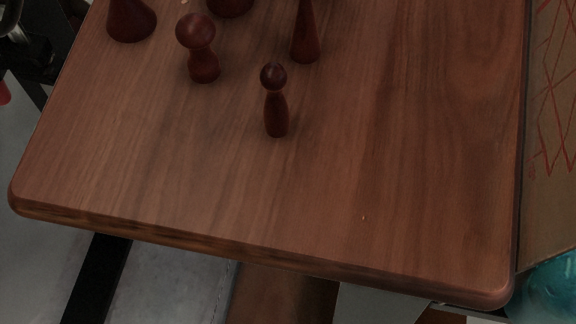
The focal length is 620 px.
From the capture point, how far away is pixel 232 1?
0.478 metres

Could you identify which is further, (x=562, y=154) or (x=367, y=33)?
(x=367, y=33)

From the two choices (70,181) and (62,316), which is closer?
(70,181)

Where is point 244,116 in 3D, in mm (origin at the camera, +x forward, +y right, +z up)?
(449, -31, 33)

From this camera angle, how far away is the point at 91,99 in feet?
1.503

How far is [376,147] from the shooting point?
0.436 meters

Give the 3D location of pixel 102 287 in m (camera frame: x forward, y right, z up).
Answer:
(1.124, -0.335, -0.227)

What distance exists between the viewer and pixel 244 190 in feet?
1.386

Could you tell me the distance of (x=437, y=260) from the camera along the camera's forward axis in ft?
1.305

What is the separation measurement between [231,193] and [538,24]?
0.282 metres

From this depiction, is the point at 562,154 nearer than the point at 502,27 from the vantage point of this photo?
Yes

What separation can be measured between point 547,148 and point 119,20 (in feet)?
1.054

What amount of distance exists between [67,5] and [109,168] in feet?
3.466

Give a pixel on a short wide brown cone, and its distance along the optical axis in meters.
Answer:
[130, 22], 0.468 meters

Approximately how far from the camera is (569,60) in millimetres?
432

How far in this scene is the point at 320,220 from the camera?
41.2 centimetres

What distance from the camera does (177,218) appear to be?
41.4cm

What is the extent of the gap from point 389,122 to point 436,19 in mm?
103

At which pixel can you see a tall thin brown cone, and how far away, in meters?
[299,49], 0.456 meters
